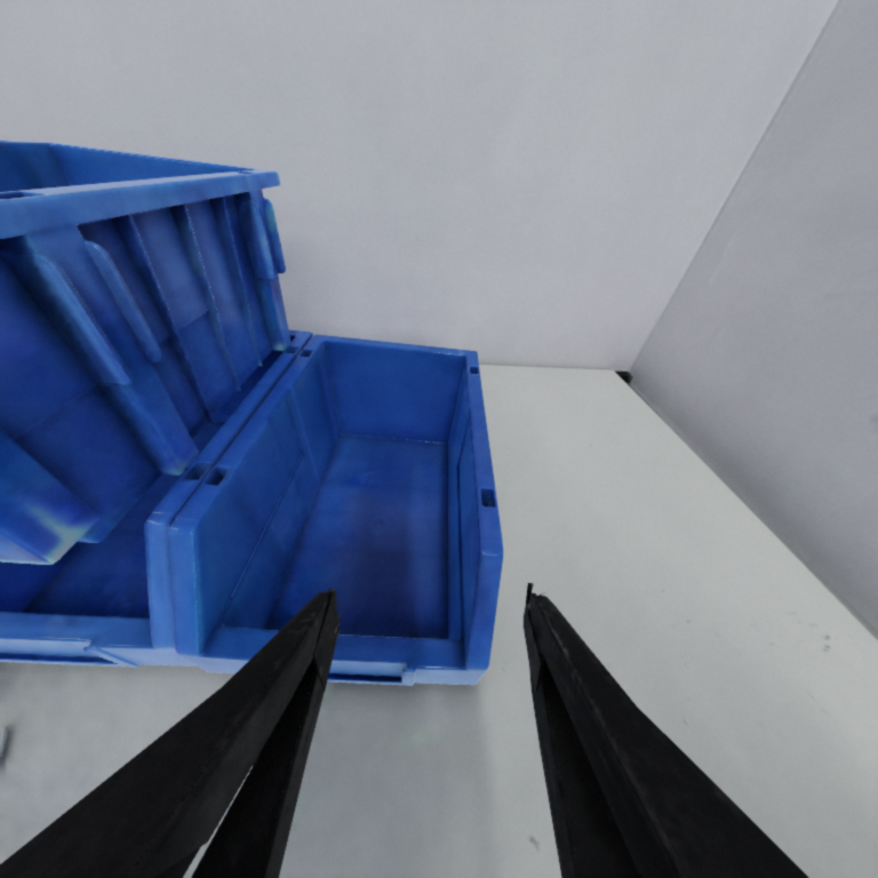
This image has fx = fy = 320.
The left-right offset of the blue bin at pixel (424, 565) with respect to the end effector is 12mm left.
With respect to the fingers, the point at (68, 609) is located on the left.
In the wrist camera view, aligning the jaws with the point at (281, 314) takes a move of 126mm left and 75mm up.
The along-axis distance from the fingertips to the blue bin at pixel (424, 565) works out to 124mm.
The point at (68, 609) lies at roughly 206mm from the camera.
The TCP must translate sideways to align with the point at (646, 504), by 213mm right.
